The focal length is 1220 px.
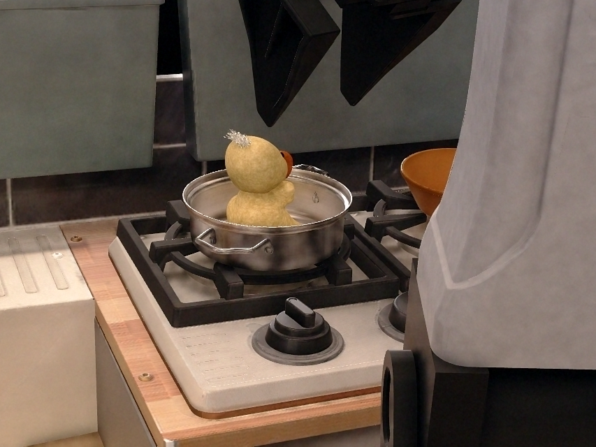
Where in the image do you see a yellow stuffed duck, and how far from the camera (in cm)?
[263, 179], 68.5 cm

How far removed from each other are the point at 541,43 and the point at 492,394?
0.353ft

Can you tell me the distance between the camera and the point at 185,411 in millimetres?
607

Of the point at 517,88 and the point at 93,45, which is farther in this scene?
the point at 93,45

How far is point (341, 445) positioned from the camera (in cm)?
65.3

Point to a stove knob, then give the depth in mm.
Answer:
(302,323), 636 mm

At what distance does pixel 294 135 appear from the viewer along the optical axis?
0.820 metres

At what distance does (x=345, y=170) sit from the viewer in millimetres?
881

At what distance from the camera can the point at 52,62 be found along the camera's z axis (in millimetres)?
739

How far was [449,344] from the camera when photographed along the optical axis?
0.336 m

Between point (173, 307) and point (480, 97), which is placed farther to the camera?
point (173, 307)

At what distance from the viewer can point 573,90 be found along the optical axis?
0.298m

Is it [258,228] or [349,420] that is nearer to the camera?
[349,420]

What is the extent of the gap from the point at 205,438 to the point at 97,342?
0.157m

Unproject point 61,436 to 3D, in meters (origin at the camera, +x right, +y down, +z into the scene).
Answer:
(-0.144, 0.129, 0.747)

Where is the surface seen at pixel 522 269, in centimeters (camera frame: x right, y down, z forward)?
(6.0, 1.2, 32.3)

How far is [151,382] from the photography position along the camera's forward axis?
632mm

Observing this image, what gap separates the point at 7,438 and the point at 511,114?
0.510m

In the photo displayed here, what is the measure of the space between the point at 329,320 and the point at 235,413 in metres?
0.098
